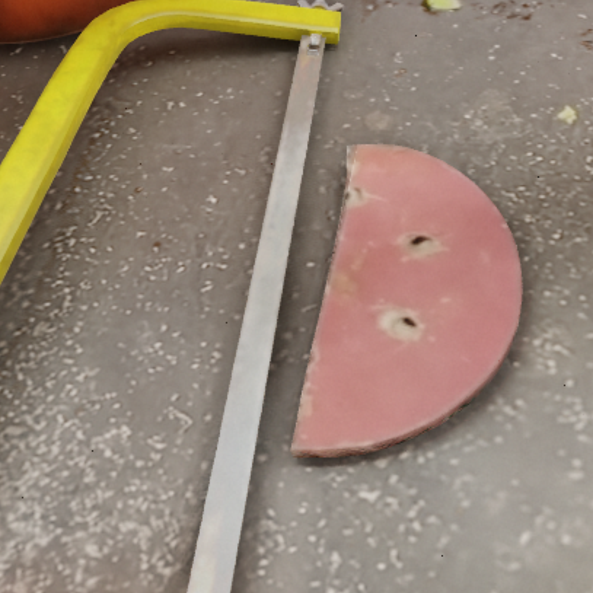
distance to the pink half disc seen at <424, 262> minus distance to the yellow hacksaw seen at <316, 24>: -10.6 cm
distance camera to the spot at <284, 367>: 28.1 cm
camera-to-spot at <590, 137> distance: 33.5 cm
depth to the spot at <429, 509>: 24.1 cm
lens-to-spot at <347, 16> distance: 42.0 cm
